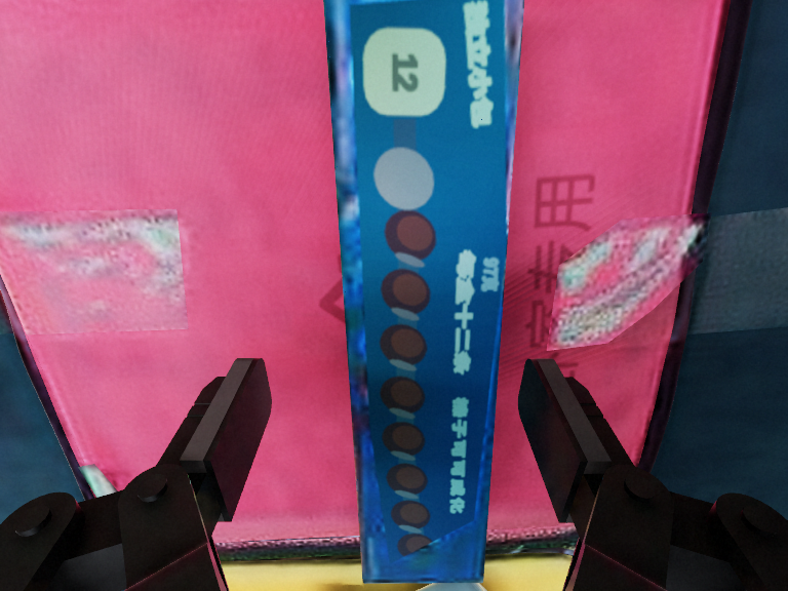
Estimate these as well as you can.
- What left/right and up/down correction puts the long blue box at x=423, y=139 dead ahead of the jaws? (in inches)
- 0.3 in to the right, then 2.6 in up
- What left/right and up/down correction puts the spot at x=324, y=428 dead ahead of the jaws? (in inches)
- 1.4 in to the left, then 2.9 in down
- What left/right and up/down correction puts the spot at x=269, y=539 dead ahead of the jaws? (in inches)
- 2.8 in to the left, then 5.8 in down
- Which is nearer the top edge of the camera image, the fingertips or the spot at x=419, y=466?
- the fingertips
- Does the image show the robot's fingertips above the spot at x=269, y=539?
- yes
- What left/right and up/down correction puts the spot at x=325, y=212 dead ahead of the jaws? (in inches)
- 1.1 in to the left, then 1.3 in up
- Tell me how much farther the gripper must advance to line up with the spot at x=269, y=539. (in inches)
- 1.2 in
